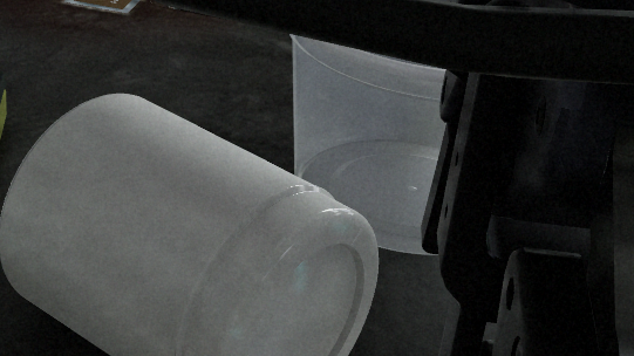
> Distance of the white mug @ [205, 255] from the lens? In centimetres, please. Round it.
32 cm
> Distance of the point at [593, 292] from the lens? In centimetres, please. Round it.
15 cm
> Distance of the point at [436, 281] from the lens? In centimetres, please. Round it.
43 cm
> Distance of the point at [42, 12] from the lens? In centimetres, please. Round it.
59 cm
